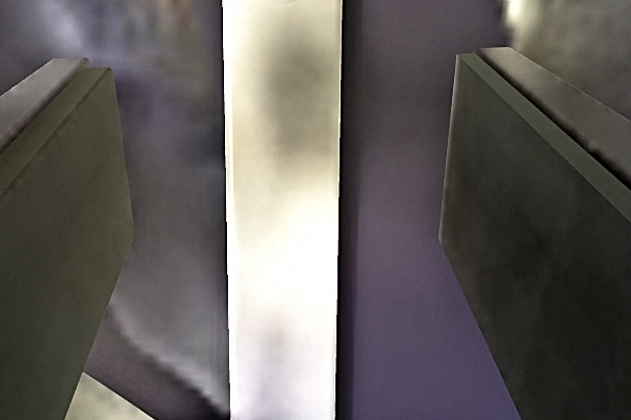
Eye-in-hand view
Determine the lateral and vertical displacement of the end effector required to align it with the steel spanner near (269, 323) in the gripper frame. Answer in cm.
left: 0.1 cm, down: 4.3 cm
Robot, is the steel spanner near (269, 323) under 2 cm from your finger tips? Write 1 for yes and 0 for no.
0
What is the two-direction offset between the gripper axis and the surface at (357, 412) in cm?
right: 1.6 cm, down: 6.5 cm
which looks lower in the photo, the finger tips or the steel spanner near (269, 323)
the steel spanner near (269, 323)
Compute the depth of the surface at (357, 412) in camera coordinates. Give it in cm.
11.8 cm
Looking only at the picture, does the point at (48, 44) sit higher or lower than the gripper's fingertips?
higher
